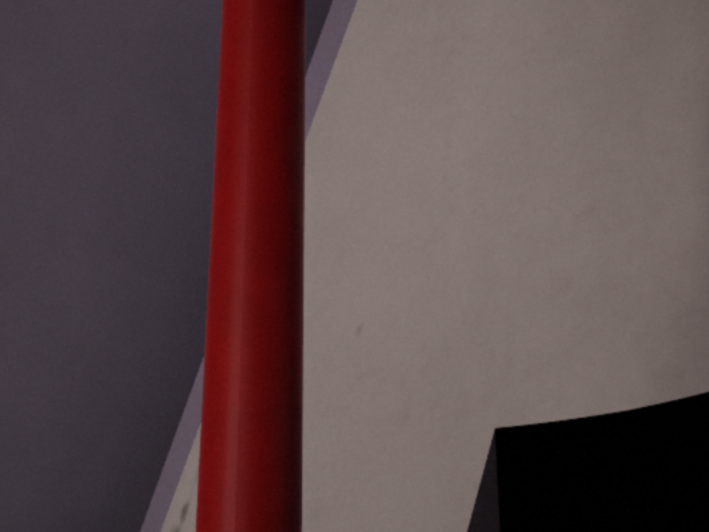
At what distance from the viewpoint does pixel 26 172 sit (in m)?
0.45

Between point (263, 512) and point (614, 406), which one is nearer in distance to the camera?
point (263, 512)

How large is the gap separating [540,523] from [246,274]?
10.7 centimetres

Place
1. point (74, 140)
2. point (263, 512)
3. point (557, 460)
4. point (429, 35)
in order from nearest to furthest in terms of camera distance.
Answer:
point (557, 460) → point (263, 512) → point (429, 35) → point (74, 140)

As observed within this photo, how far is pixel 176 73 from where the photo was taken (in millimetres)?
487

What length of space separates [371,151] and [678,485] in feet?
1.33

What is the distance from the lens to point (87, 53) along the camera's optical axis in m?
0.46

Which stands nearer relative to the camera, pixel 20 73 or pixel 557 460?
pixel 557 460

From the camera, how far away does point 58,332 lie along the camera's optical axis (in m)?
0.47

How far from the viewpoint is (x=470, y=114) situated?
1.268ft

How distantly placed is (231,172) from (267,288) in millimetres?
17

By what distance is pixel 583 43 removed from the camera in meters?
0.36

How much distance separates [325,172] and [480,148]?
0.08 meters

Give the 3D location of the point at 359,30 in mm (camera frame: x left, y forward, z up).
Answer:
(-2, 454, 101)

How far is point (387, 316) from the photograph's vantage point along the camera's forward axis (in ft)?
1.26

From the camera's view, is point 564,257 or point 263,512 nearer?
point 263,512

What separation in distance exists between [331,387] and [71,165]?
6.37 inches

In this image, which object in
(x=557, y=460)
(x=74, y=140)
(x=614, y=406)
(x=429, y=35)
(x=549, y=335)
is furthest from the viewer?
(x=74, y=140)

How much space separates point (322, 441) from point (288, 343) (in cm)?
26.7

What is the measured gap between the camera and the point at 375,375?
377mm

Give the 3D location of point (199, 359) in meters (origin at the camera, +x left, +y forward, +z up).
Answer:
(0.077, 0.518, -0.046)

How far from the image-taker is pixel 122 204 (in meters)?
0.48

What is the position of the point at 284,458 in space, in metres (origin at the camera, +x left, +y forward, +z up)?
(0.008, 0.118, -0.022)
